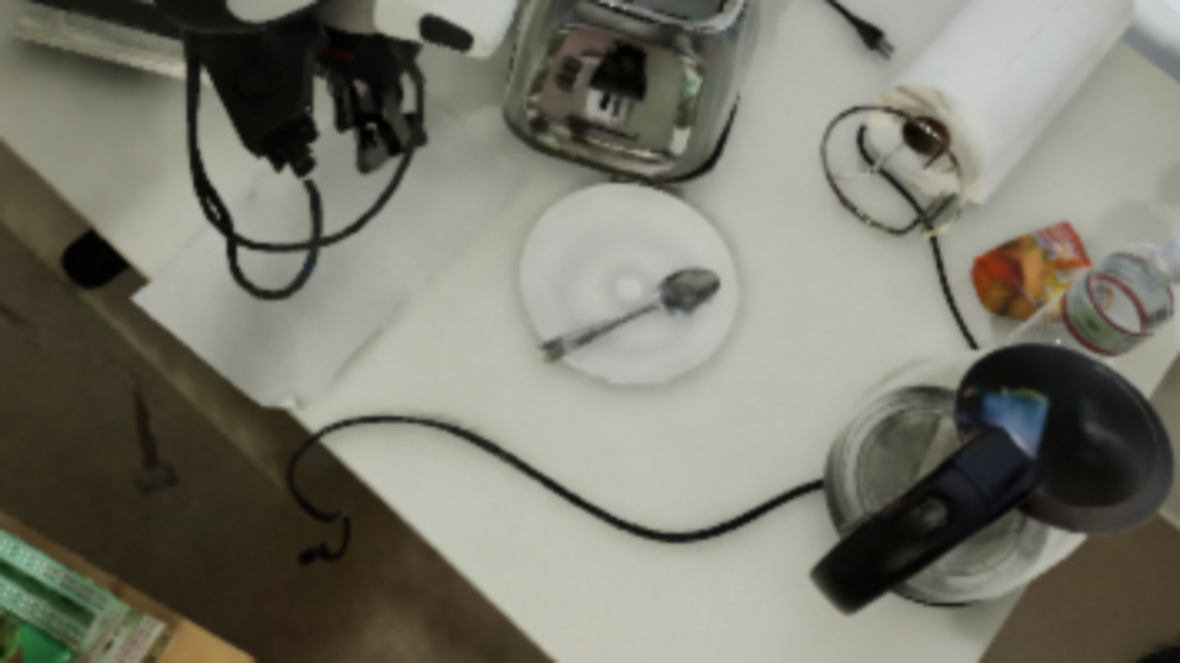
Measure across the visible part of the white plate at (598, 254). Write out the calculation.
Real size ≈ 17.0 cm
Opposite edges: (551, 206), (706, 361)
Size in pixels = √((706 - 551)² + (361 - 206)²) = 219 px
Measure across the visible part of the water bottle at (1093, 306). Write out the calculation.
Real size ≈ 6.1 cm
Opposite edges: (1073, 283), (1129, 350)
Size in pixels = √((1129 - 1073)² + (350 - 283)²) = 87 px
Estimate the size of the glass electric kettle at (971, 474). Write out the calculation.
Real size ≈ 20.5 cm
Opposite edges: (840, 540), (1139, 390)
Size in pixels = √((1139 - 840)² + (540 - 390)²) = 335 px
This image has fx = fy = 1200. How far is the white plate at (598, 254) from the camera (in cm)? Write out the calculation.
Depth = focal length · real size / size in pixels = 1200 · 17.0 / 219 = 93.2 cm
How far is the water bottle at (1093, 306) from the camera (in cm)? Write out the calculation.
Depth = focal length · real size / size in pixels = 1200 · 6.1 / 87 = 84.1 cm
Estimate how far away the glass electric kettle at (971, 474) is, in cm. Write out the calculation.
Depth = focal length · real size / size in pixels = 1200 · 20.5 / 335 = 73.4 cm
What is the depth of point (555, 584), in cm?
82.5
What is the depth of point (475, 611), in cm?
153.3
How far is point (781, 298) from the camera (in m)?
0.957
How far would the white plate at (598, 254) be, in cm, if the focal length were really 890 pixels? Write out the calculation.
Depth = focal length · real size / size in pixels = 890 · 17.0 / 219 = 69.1 cm
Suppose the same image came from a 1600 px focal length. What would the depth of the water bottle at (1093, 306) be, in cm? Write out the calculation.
Depth = focal length · real size / size in pixels = 1600 · 6.1 / 87 = 112.2 cm
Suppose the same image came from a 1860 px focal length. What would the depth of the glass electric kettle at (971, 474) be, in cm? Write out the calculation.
Depth = focal length · real size / size in pixels = 1860 · 20.5 / 335 = 113.8 cm
